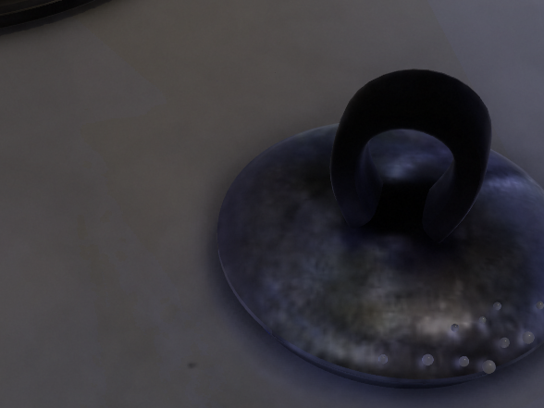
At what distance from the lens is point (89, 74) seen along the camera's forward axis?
0.35 metres

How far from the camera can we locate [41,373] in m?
0.29

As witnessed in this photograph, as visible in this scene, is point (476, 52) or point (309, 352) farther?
point (476, 52)

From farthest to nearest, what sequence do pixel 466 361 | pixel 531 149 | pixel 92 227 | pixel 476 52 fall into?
pixel 476 52, pixel 531 149, pixel 92 227, pixel 466 361

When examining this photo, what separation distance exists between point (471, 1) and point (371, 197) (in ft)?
0.35

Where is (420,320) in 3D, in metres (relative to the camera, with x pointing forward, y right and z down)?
(0.286, 0.029, 0.022)

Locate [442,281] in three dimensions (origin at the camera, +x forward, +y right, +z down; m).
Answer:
(0.292, 0.033, 0.015)

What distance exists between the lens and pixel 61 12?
0.37 metres

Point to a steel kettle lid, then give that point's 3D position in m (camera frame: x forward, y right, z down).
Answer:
[343, 228], at (0.299, 0.014, 0.005)

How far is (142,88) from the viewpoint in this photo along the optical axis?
35.2cm

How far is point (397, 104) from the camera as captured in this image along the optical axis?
0.28 meters

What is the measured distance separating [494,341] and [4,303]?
97 millimetres

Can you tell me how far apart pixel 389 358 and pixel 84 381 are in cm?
5.8

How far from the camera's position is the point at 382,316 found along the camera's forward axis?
0.939 feet

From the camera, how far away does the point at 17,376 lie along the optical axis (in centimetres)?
28.5

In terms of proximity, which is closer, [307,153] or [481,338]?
[481,338]

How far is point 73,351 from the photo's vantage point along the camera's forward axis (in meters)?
0.29

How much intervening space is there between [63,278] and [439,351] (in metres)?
0.08
